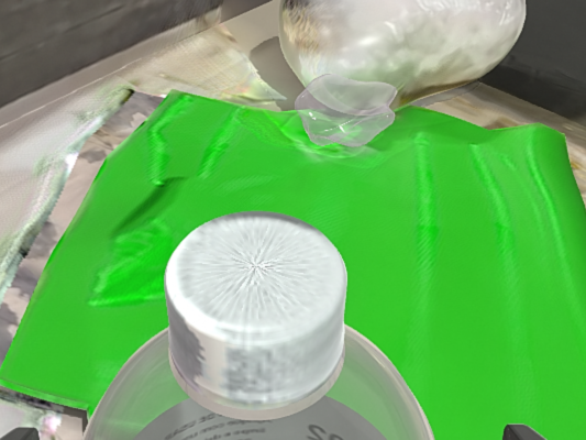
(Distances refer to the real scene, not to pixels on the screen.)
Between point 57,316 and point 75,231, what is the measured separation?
71mm

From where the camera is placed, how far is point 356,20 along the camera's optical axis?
528 millimetres

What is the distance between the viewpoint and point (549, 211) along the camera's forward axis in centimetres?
47.0

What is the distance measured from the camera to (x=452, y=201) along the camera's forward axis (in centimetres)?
47.9

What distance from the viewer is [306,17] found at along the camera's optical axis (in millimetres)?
545

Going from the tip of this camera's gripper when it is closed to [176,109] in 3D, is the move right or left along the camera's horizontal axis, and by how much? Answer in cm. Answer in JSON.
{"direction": "left", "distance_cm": 8.3}

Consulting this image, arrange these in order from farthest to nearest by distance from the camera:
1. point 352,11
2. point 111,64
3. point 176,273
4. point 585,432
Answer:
point 111,64, point 352,11, point 585,432, point 176,273

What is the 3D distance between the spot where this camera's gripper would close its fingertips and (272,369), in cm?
1.5

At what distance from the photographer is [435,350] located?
398 millimetres

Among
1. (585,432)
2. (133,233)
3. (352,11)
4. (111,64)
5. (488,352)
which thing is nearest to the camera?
(585,432)

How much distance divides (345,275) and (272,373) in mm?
20

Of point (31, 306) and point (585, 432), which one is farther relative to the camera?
point (31, 306)

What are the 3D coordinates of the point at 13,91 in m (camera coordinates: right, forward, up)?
(-0.208, 0.567, 0.095)

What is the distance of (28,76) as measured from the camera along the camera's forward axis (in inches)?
22.45

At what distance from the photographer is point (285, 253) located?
0.426 feet

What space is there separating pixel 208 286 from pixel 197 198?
367mm

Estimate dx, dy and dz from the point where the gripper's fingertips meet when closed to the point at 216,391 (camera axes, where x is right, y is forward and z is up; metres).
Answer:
(-0.009, 0.015, 0.006)

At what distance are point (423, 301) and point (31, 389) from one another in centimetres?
20.8

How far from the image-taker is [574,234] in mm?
457

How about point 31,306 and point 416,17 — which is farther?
point 416,17

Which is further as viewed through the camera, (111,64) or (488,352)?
(111,64)

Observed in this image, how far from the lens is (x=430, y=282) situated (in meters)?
0.432

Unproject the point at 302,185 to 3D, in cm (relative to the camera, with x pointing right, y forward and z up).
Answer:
(0.6, 49.5, 2.2)

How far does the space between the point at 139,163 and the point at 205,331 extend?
41.0 centimetres

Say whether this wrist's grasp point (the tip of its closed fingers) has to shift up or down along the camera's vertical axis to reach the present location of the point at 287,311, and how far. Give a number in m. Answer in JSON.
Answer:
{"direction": "up", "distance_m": 0.020}

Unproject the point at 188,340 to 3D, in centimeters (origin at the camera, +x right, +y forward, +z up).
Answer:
(-1.7, 12.3, -1.9)

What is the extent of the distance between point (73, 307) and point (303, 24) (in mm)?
261
